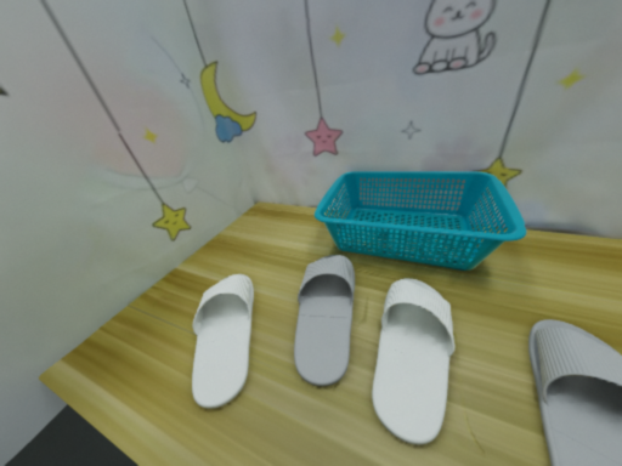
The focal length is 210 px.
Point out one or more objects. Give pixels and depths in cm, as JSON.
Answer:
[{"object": "white slipper", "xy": [395, 396], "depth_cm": 25.9}, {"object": "blue plastic basket", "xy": [457, 217], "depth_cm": 52.1}, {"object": "grey slipper", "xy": [329, 279], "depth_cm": 41.9}]

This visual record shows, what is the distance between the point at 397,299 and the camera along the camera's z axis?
314 millimetres

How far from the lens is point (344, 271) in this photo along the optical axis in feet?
1.246

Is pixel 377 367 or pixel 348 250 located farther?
pixel 348 250

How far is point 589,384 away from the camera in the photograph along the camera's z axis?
247 millimetres

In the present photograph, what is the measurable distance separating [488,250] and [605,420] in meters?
0.209

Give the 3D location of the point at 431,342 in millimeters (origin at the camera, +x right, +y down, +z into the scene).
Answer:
(172, 157, 303)

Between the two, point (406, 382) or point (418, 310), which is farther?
point (418, 310)

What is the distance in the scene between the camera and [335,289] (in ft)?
1.307

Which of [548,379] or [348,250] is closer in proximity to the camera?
[548,379]

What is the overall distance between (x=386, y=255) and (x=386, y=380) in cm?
23.4

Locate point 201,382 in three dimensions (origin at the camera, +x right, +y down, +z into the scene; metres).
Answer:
(-0.153, 0.208, 0.295)

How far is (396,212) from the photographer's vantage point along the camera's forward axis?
1.894ft

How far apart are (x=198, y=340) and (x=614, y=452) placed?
0.496 m

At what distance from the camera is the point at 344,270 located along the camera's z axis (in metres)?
0.383

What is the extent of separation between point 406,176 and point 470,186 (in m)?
0.141

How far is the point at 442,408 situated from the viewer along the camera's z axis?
244 millimetres

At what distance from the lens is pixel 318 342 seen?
0.322m
